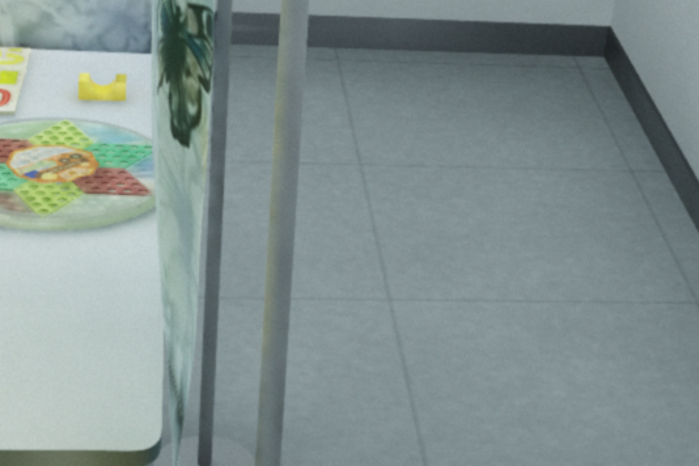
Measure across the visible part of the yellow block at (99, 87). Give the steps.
Actual size ≈ 6.0 cm
Edges: (78, 87), (125, 87)
Size in the image = 125 − 78 = 47 px
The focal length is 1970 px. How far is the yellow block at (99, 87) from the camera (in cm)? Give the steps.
Distance from the camera = focal length × actual size ÷ size in the image = 1970 × 6.0 ÷ 47 = 251.5 cm
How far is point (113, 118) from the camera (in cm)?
252.7
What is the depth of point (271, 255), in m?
1.63
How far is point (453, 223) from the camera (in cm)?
404.6
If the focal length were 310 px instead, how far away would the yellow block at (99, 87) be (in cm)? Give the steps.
Distance from the camera = focal length × actual size ÷ size in the image = 310 × 6.0 ÷ 47 = 39.6 cm
